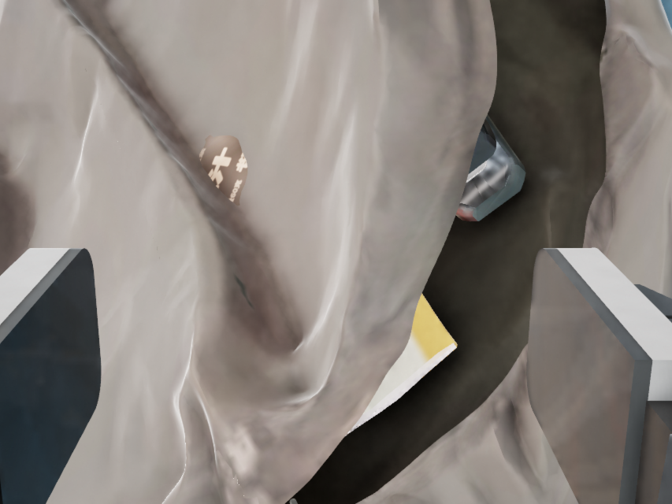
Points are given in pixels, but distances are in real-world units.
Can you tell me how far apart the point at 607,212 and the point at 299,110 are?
0.328ft

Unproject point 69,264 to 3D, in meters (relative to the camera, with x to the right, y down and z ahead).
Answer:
(-0.031, 0.002, 0.107)

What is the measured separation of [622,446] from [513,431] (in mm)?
180

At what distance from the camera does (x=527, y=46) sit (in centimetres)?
33.9

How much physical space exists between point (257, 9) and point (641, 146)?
135mm

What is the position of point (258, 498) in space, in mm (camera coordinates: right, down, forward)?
(-22, 69, 257)

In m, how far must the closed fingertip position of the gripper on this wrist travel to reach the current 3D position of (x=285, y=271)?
0.182

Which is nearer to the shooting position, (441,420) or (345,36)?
(345,36)

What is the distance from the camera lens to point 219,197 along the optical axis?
324 mm

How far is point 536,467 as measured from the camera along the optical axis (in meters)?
0.257

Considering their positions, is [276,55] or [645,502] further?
[276,55]

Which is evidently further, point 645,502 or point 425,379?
point 425,379

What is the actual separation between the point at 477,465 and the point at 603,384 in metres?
0.177

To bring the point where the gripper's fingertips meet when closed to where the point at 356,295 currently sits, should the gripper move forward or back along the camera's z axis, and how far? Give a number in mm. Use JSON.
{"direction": "forward", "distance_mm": 127}

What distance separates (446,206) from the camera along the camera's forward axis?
0.248 metres

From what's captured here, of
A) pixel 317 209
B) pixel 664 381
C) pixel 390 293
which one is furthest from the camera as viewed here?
pixel 317 209

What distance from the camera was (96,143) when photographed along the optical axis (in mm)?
352

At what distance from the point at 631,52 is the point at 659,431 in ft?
0.732

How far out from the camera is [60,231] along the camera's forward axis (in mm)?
379

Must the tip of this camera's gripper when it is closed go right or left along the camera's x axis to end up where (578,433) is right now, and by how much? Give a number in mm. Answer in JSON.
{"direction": "right", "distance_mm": 29}

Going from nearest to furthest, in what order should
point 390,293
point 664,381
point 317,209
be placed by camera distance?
point 664,381 < point 390,293 < point 317,209

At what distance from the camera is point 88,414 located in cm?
11.6

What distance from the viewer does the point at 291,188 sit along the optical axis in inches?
11.94

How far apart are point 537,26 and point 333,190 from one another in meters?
0.121

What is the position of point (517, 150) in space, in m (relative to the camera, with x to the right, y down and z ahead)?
(0.063, -0.035, 0.320)

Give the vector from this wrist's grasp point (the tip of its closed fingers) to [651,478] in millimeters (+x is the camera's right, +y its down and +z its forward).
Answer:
(31, 11, -36)

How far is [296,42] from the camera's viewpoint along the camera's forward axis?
0.961 ft
